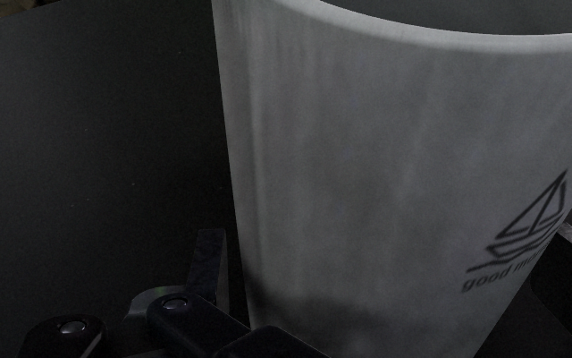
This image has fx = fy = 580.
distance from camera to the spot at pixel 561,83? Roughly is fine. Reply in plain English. The range from the camera to the spot at pixel 561,83 is 0.08 m.
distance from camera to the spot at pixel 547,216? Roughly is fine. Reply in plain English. The range from the camera to the spot at pixel 547,216 is 0.10 m.
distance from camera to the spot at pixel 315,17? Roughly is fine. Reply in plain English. The range from the camera to the spot at pixel 315,17 is 0.08 m.
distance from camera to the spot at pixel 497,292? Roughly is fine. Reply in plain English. The range from the camera to the spot at pixel 497,292 is 0.12 m.
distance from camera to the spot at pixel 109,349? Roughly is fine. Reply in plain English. The range from the camera to the spot at pixel 109,349 is 0.11 m.
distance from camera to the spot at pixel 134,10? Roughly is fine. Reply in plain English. The range from the camera to the spot at pixel 134,10 is 0.33 m.
